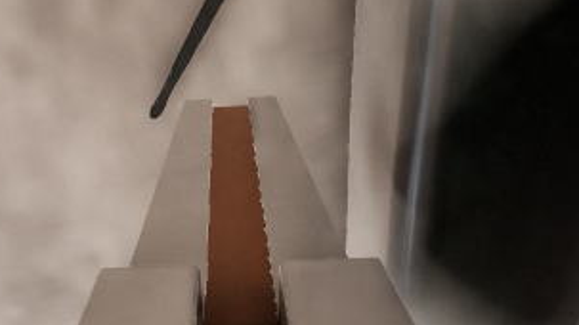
<question>Could you estimate how far the spot at (226, 117) is from the camera?</question>
<answer>74mm.</answer>
<question>Which is nearest the camera out of the spot at (180, 75) and the spot at (564, 148)?</question>
<answer>The spot at (564, 148).</answer>
<question>In this picture, how far from the camera is the spot at (459, 259)?</question>
<answer>240mm.</answer>
<question>Estimate the true distance between the spot at (488, 37) and the spot at (430, 111).</question>
<answer>30mm.</answer>
